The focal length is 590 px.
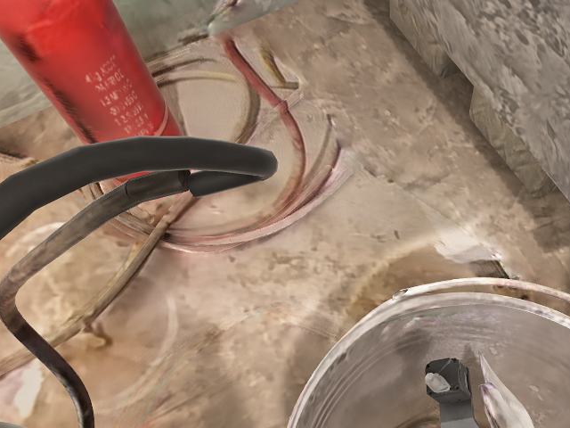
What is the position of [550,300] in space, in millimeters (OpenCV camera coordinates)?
(371, 120, 812)

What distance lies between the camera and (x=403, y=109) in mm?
1017

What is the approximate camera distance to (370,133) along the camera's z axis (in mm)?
1003

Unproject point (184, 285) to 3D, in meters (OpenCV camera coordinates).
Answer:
(-0.154, 0.110, 0.907)

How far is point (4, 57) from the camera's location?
1029mm

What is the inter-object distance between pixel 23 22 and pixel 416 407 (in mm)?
643

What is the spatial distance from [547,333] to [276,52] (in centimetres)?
77.5

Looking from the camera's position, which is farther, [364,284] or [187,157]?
[364,284]

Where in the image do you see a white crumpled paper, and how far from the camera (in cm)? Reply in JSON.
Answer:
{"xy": [515, 415], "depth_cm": 51.4}

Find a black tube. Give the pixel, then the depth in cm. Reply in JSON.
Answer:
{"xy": [20, 192], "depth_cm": 22.8}

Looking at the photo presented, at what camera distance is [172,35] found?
3.718 ft

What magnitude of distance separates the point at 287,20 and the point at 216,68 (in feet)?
0.580

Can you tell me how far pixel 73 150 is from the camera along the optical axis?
24.9 cm

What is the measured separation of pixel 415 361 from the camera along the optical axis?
0.619 m

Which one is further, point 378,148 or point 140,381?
point 378,148

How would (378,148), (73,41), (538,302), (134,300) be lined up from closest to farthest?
(73,41), (538,302), (134,300), (378,148)

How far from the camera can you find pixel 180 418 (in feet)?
2.672

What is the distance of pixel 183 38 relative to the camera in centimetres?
115.1

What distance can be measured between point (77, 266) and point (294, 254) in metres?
0.354

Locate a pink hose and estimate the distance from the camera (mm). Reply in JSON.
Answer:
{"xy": [314, 203], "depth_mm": 934}
